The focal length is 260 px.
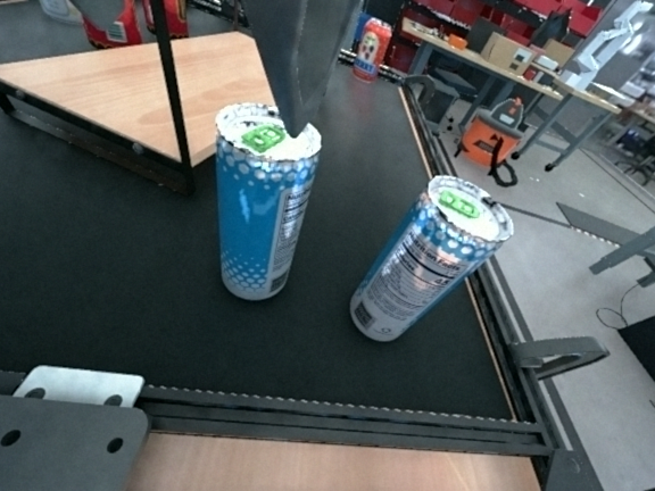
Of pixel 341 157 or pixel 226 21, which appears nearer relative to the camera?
pixel 341 157

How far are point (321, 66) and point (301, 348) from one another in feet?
0.611

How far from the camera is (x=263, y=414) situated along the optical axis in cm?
16.3

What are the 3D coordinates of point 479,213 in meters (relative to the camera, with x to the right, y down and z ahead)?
(0.086, -0.018, 0.141)

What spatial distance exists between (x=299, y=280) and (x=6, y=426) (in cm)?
17.2

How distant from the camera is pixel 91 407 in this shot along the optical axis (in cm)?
13.5

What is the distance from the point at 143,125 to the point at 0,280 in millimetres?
160

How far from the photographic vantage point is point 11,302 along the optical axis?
179mm

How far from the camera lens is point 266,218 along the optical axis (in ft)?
0.482

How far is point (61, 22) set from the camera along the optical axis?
44.3 centimetres

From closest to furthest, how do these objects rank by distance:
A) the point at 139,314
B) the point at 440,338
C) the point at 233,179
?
the point at 233,179, the point at 139,314, the point at 440,338

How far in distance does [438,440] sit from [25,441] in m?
0.214

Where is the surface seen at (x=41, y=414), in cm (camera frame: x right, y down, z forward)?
(-13.0, 7.7, 13.0)

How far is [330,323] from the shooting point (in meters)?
0.223

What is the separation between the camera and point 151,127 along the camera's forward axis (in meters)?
0.261

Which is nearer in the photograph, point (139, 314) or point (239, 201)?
point (239, 201)

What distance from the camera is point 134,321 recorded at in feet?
0.620
